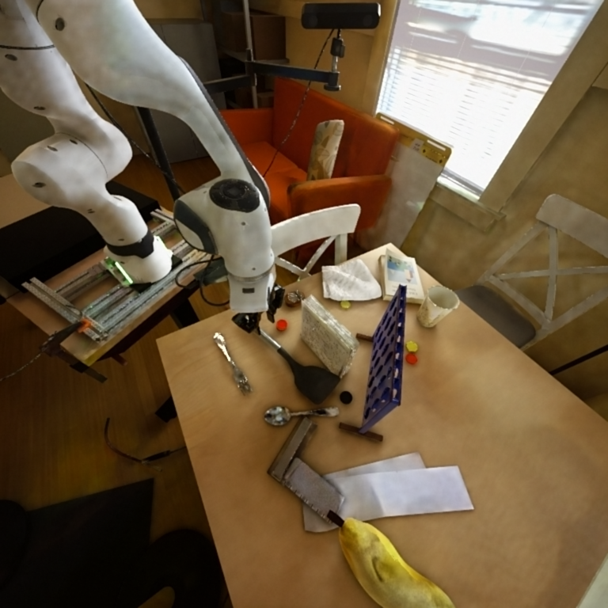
The chair located at [507, 321] or point [381, 507]: which one is farther away from the camera? Farther: the chair located at [507, 321]
Find the depth of the spatula located at [315, 380]. [centimeters] Roughly is fine. I'd say 62 cm.
Need depth of point [552, 241] from the camera. [centimeters] Roughly is fine. The camera is 102 cm from point [552, 241].
I'm checking: point [13, 204] further than 70 cm from the camera? Return a boolean. True
Which of point [419, 196] and point [107, 582] is the camera farther from? It would be point [419, 196].
